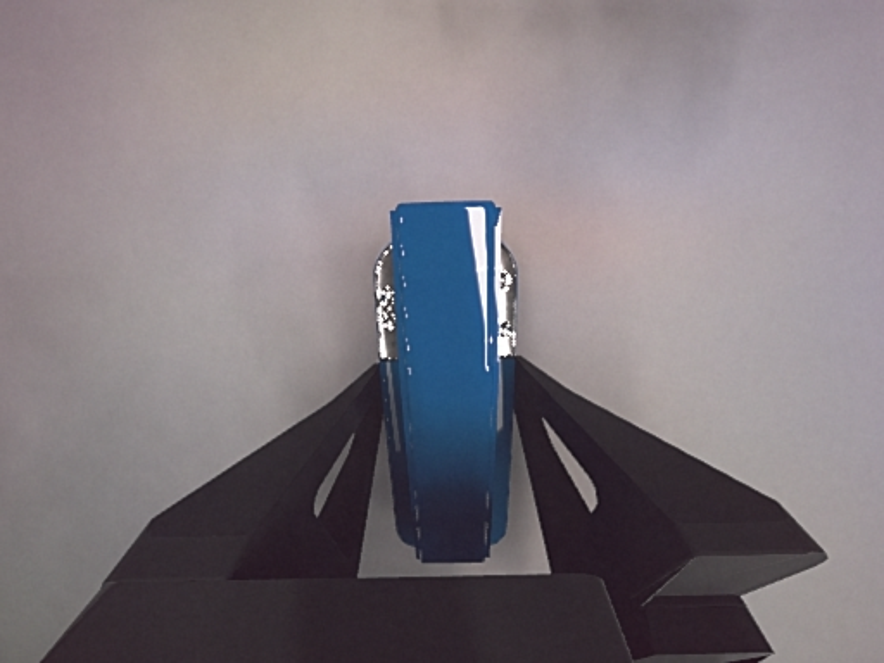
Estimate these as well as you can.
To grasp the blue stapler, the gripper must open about 54 mm.
